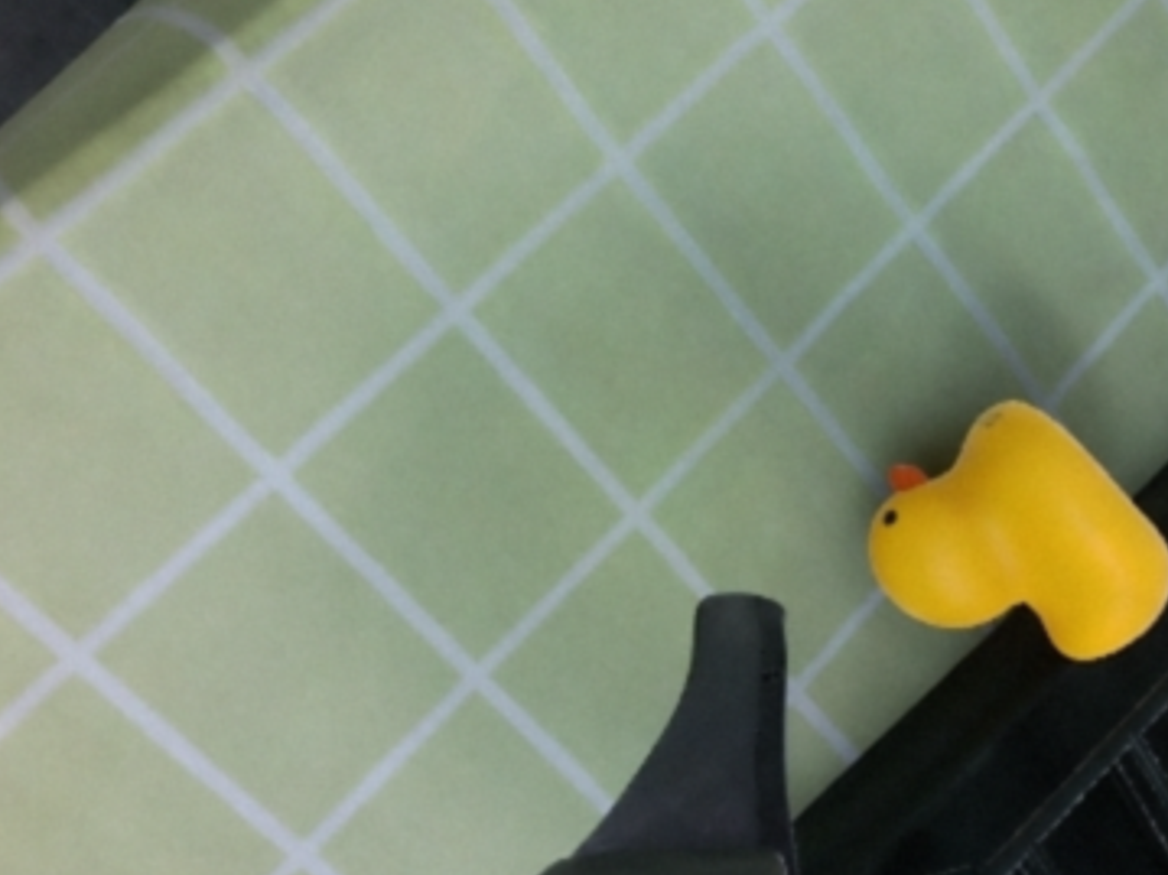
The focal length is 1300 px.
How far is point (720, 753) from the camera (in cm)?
9.1
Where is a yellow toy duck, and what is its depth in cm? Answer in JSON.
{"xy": [993, 561], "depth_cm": 22.8}
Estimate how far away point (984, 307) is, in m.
0.257
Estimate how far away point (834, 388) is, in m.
0.245
